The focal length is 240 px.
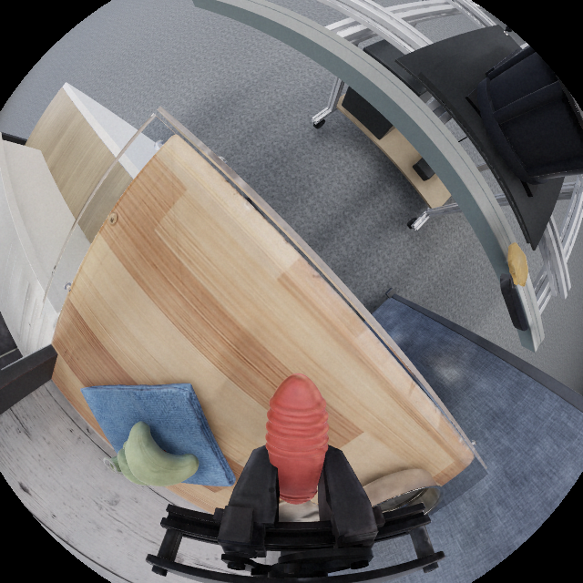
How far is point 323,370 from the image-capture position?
0.426 feet

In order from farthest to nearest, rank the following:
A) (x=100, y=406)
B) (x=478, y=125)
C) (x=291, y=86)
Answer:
(x=291, y=86) > (x=100, y=406) > (x=478, y=125)

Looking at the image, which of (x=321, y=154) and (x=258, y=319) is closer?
(x=258, y=319)

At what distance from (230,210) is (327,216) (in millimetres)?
622

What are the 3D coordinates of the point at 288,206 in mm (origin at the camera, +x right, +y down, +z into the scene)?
(-10, -258, 684)

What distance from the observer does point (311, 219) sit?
2.268 feet

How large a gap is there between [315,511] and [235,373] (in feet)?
0.35

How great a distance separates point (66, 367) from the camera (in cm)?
13.2

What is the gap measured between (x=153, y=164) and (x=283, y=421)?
146 mm

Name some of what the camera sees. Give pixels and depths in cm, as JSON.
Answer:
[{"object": "white panel", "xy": [116, 143], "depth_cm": 20.4}]

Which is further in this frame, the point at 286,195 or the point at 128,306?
the point at 286,195

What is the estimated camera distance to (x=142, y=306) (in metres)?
0.12

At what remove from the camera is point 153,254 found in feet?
0.38

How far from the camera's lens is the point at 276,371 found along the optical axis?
0.13 m

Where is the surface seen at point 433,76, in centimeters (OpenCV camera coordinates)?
(9.1, -13.8, 8.6)

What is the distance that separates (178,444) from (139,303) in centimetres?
10.5

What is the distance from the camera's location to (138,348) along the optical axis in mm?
127

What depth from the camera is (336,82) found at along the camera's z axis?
42.3 cm
